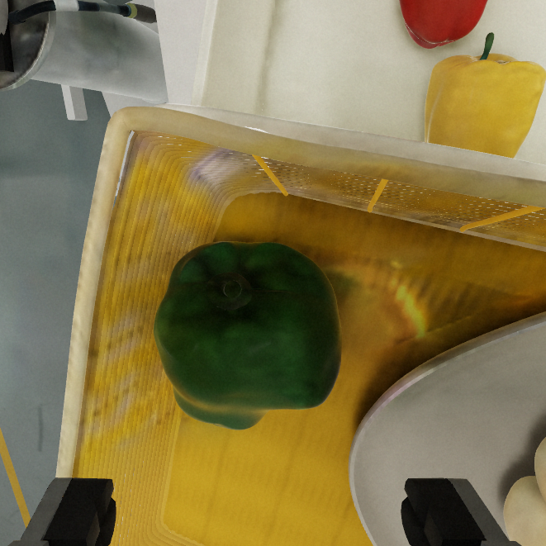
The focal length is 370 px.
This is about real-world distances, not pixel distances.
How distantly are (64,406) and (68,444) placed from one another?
2.2 centimetres

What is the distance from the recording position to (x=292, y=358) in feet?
0.450

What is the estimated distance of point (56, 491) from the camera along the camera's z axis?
9.1cm

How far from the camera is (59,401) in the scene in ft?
5.642

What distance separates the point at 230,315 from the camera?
14.2 centimetres

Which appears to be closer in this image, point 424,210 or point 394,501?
point 424,210

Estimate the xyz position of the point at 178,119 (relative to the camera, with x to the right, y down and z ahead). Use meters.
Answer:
(-0.033, -0.052, 0.116)

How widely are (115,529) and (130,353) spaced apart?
14.0 centimetres

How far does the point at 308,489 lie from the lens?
251mm

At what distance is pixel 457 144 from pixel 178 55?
0.379 m

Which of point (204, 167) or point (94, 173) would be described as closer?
point (204, 167)

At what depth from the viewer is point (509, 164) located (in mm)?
181

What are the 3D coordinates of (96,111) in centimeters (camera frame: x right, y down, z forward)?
(-64.0, -58.3, 121.3)

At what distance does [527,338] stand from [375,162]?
0.127 m

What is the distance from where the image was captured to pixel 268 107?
1.078 ft

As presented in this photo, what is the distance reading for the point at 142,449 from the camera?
0.230 metres

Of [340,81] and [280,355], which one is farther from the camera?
[340,81]

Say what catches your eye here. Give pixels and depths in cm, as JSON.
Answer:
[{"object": "green bell pepper", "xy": [216, 344], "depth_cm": 13.5}, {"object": "yellow bell pepper", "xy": [458, 86], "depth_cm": 26.2}]
